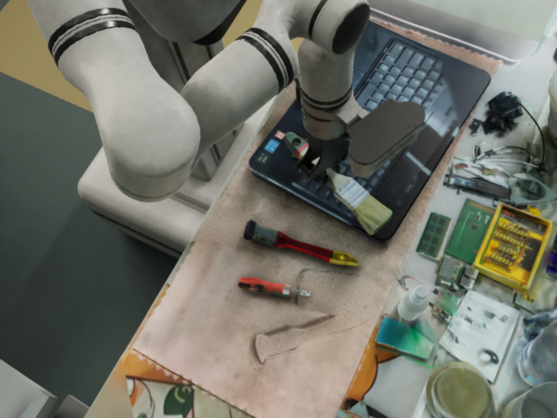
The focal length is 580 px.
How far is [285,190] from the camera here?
886mm

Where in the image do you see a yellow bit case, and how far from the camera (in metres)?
(508, 247), 0.825 metres

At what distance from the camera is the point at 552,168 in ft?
2.863

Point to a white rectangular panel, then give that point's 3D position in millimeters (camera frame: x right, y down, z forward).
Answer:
(481, 339), at (274, 177, 787)

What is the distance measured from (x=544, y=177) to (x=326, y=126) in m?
0.399

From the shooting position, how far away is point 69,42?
44.3 cm

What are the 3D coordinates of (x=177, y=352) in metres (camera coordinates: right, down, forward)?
(-0.143, 0.202, 0.820)

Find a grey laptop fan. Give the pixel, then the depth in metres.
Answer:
(524, 186), 0.863 metres

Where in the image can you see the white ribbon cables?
(468, 167)

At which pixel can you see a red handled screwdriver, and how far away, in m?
[259,286], 0.831 m

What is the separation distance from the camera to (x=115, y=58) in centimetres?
43.6

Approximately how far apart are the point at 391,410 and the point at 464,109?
0.466 meters

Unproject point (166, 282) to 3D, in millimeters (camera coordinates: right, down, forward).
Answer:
(-167, 110, 866)

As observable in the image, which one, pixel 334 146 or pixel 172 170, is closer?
pixel 172 170

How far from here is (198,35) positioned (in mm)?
802

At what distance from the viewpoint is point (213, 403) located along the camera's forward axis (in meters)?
0.791

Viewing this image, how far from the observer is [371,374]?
0.788m

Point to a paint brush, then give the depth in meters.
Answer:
(368, 204), 0.807 meters

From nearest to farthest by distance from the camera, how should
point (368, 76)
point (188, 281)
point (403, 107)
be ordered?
point (403, 107)
point (188, 281)
point (368, 76)

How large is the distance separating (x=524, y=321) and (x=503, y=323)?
1.03 inches

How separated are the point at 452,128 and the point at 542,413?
420 millimetres

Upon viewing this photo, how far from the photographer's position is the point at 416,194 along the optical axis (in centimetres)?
85.8

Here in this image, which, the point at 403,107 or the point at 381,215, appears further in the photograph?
the point at 381,215
